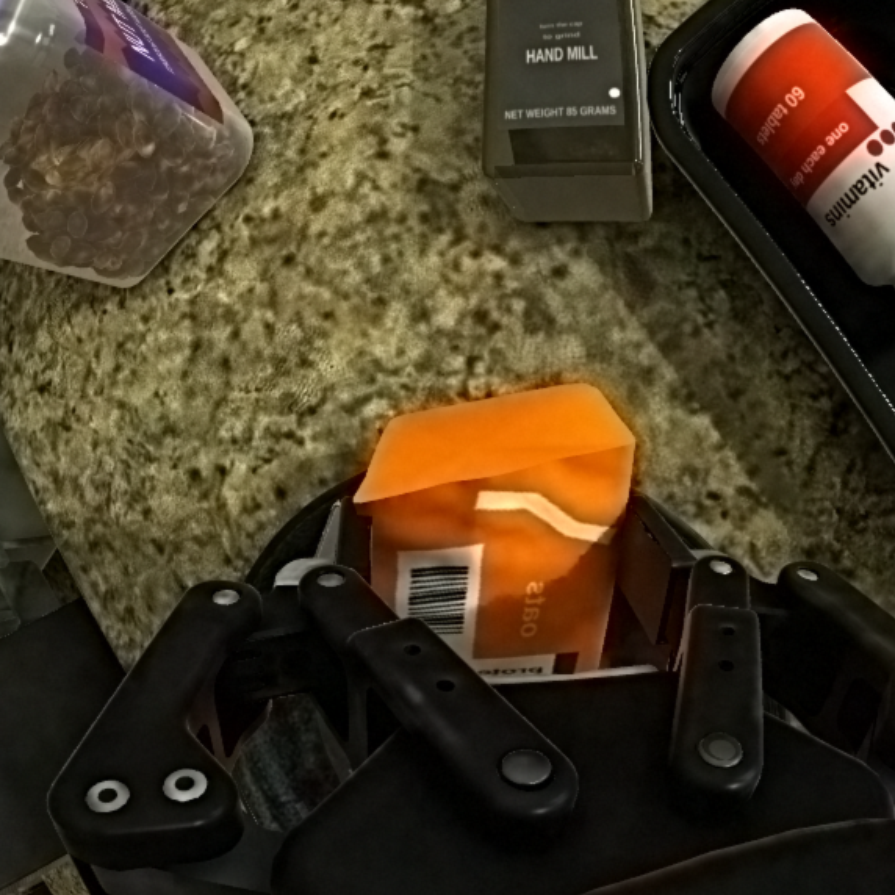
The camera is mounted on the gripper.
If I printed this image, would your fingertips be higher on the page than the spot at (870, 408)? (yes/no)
no
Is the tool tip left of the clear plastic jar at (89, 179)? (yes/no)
no
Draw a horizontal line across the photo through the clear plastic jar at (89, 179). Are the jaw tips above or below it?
below
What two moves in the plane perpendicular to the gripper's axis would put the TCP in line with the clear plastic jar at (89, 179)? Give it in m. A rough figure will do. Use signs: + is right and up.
-0.15, 0.10
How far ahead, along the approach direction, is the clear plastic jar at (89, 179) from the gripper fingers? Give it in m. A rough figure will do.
0.10
